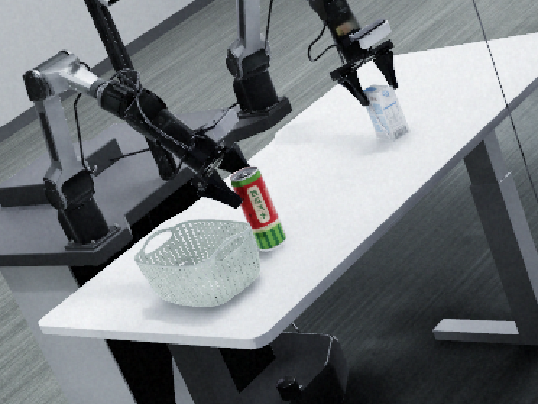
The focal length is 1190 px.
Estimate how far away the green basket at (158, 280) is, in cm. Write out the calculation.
Actual span ≈ 20.6 cm
Opposite edges: (147, 280), (255, 244)
Apparent span = sqrt((255 - 147)^2 + (280 - 244)^2) = 114 px
Distance = focal length * actual span / apparent span = 1190 * 20.6 / 114 = 215.0 cm
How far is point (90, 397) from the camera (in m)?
3.06
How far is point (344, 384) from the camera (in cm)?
302.7
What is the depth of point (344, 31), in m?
2.33
